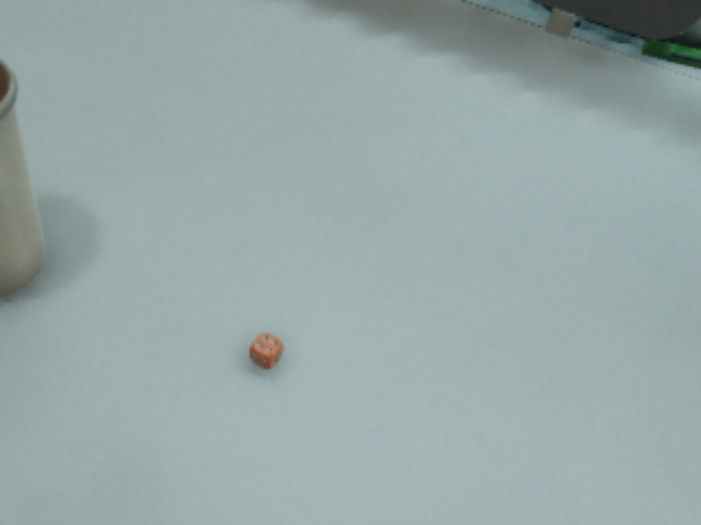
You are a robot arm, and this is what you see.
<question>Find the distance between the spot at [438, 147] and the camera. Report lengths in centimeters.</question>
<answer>40.5 centimeters.</answer>
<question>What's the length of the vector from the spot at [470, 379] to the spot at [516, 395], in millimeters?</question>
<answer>I'd say 22 millimeters.</answer>
